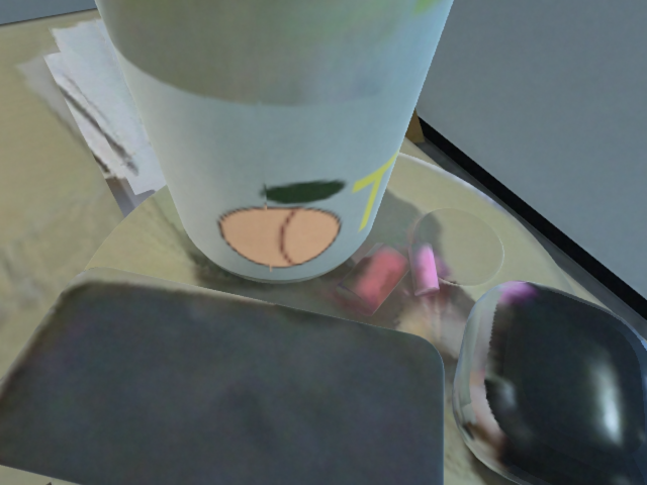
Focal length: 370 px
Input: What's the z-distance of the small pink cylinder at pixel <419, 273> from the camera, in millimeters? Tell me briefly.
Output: 135 millimetres.
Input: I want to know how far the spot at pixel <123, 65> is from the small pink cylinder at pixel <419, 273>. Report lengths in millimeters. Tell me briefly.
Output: About 107 millimetres, straight-line.
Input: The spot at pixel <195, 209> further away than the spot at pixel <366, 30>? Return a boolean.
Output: True
